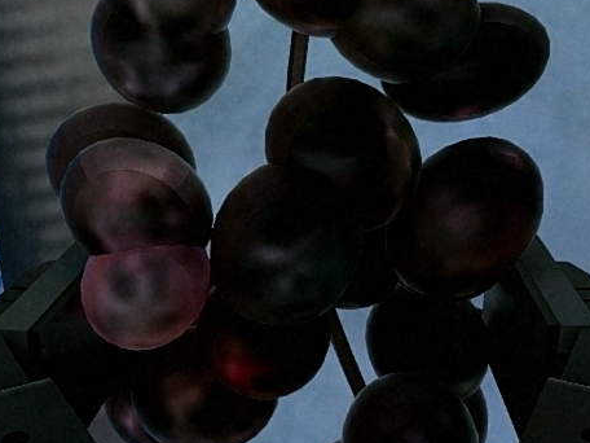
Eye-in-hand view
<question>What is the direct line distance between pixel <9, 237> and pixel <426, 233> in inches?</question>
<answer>7.5 in</answer>
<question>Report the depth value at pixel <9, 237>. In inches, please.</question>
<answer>11.1 in</answer>
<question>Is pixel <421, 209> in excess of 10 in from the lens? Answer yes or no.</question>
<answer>No</answer>
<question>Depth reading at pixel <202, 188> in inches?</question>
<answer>5.0 in</answer>
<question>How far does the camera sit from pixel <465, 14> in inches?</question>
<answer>5.0 in</answer>
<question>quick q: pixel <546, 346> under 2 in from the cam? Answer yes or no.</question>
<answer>No</answer>
